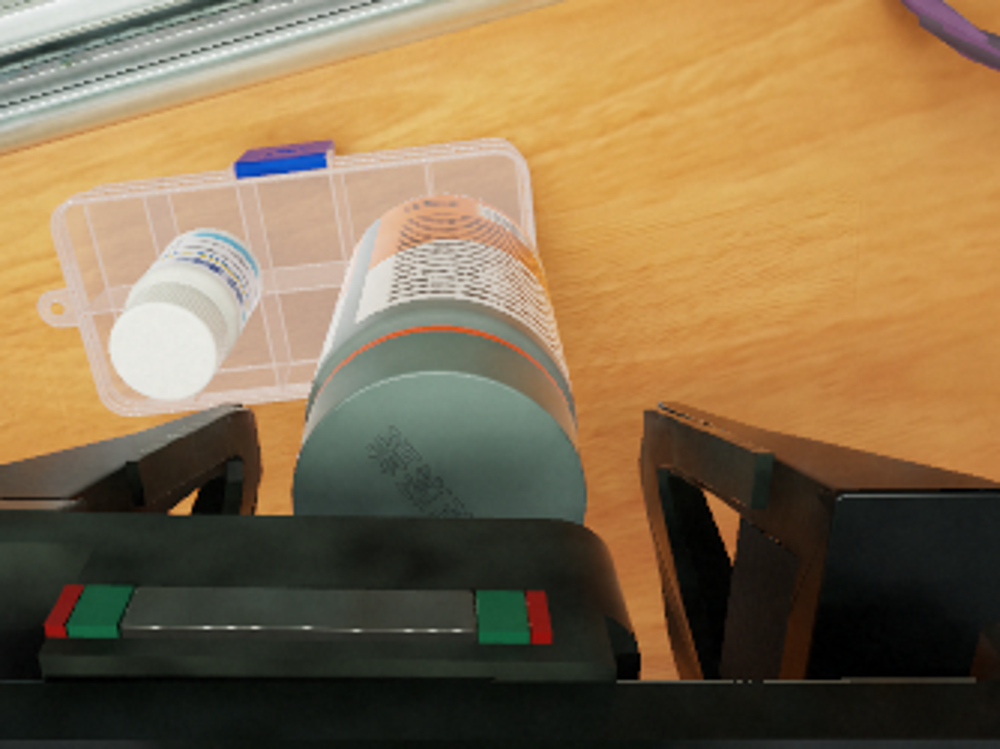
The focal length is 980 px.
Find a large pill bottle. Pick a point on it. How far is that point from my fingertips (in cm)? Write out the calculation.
Where the fingertips would meet: pixel (449, 442), depth: about 17.4 cm
Large pill bottle: pixel (489, 289), depth: about 19.1 cm
Forward = object depth - fingertip depth = 19.1 - 17.4 = 1.7 cm
Right of the fingertips: about 0.8 cm
Down from the fingertips: about -2.8 cm
Straight-line distance = sqrt(forward^2 + right^2 + down^2) = sqrt(1.7^2 + 0.8^2 + (-2.8)^2) = 3.4 cm
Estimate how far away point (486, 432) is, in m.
0.161
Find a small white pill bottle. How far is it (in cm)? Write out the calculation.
Location: (196, 268)
Edges: (158, 258), (250, 308)
Apparent size = sqrt((250 - 158)^2 + (308 - 258)^2) = 105 px
Real size: about 2.5 cm
Depth = focal length * real size / apparent size = 980 * 2.5 / 105 = 23.3 cm
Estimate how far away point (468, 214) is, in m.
0.235
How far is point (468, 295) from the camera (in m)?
0.185
